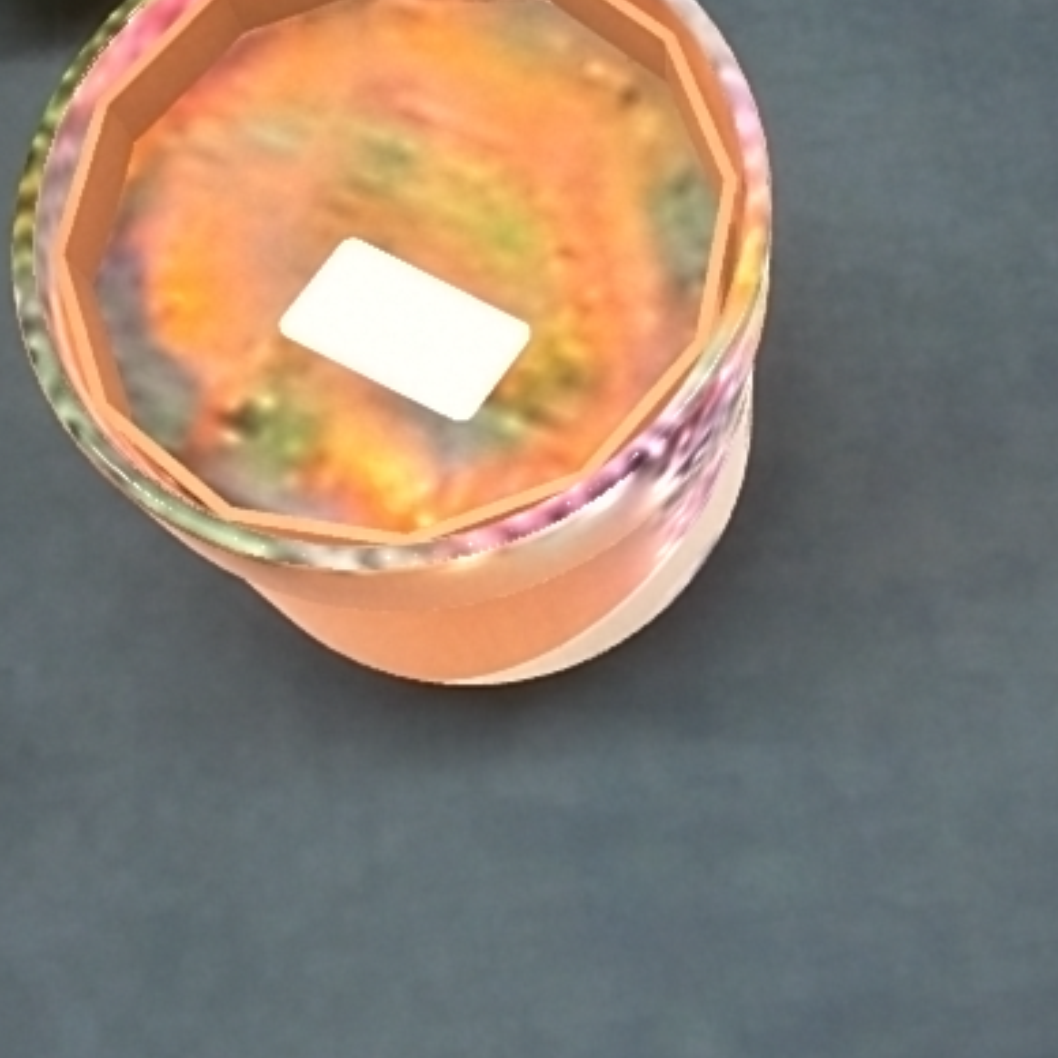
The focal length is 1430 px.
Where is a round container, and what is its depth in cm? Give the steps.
Position in the image: (224, 17)
Edges: (79, 349), (714, 126)
Span in the image = √((714 - 79)² + (349 - 126)²) = 673 px
Actual span ≈ 7.7 cm
Depth = focal length · actual span / span in the image = 1430 · 7.7 / 673 = 16.4 cm
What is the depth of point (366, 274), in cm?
15.5
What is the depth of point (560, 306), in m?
0.165
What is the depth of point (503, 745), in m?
0.210
